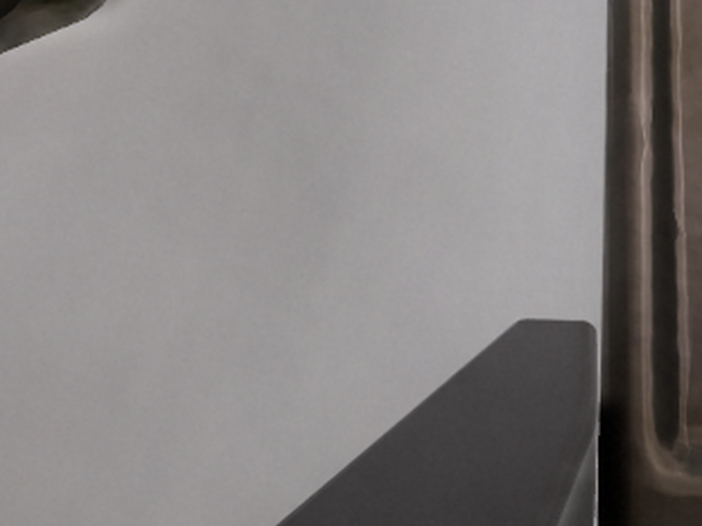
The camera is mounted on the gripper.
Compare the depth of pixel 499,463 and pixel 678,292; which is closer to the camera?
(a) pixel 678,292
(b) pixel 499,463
b
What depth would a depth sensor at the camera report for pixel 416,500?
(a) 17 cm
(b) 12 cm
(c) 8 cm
c
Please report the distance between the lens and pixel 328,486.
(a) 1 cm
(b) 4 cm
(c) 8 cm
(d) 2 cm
c
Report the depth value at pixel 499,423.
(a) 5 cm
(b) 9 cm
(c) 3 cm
b
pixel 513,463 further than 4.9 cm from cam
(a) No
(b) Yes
b
